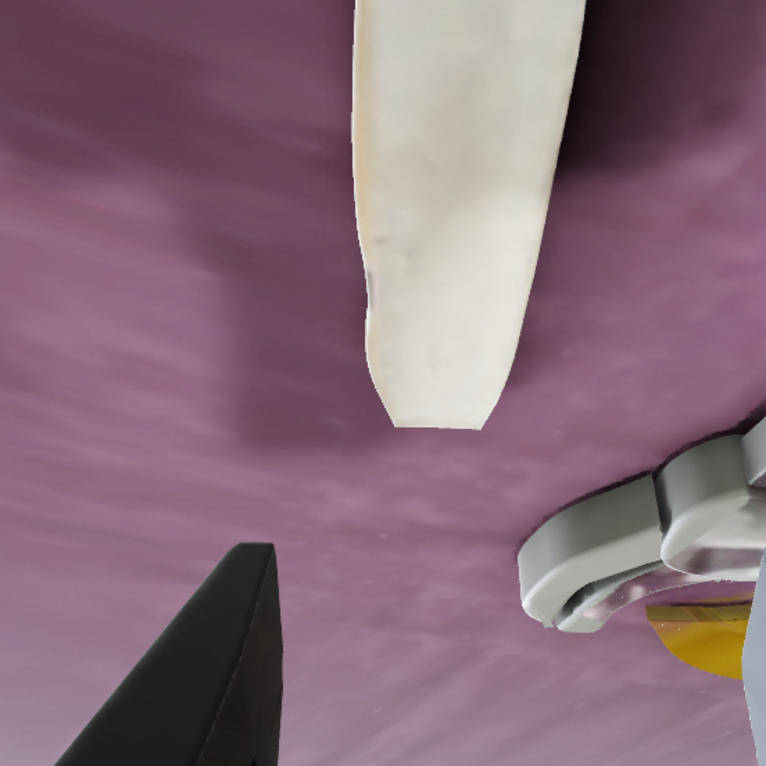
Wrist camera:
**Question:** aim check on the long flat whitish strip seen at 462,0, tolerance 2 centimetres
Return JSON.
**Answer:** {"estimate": false}

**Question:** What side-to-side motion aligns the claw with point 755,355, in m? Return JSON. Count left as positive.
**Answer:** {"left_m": -0.049}

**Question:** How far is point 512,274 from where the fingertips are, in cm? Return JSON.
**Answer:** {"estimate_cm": 7.7}

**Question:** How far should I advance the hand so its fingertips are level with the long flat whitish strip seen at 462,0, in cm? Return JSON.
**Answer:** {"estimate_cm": 6.0}

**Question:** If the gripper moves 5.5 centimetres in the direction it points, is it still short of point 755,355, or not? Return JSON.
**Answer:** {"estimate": true}

